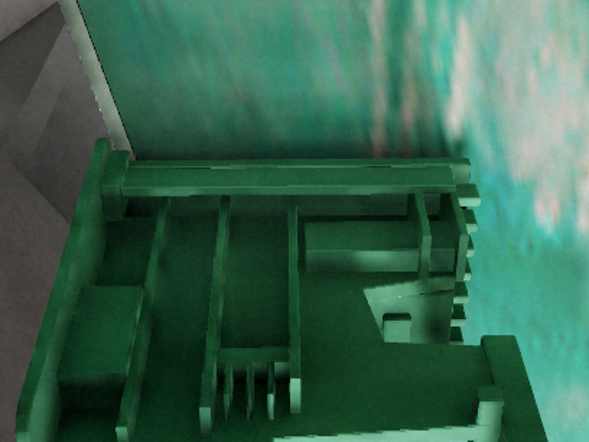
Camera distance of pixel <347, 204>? The camera is 14.9 centimeters from pixel <347, 204>.
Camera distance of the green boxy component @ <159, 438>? The camera is 11.0 centimeters from the green boxy component @ <159, 438>.
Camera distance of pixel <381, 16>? The camera is 13.8 centimeters from pixel <381, 16>.
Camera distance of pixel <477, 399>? The camera is 11.1 centimeters from pixel <477, 399>.
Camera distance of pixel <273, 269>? The camera is 13.7 centimeters from pixel <273, 269>.
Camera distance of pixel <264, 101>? The camera is 14.5 centimeters from pixel <264, 101>.
